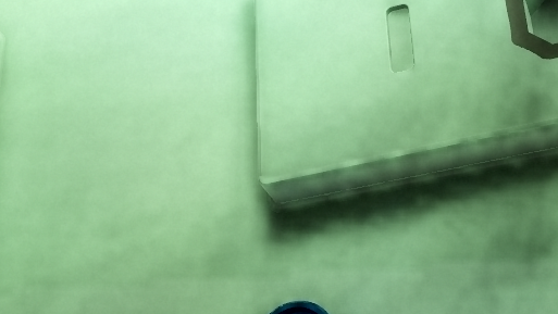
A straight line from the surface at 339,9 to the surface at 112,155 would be 54 mm long.
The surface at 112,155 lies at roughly 221 mm from the camera.
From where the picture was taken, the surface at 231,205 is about 205 mm away.
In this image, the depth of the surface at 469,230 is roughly 185 mm.
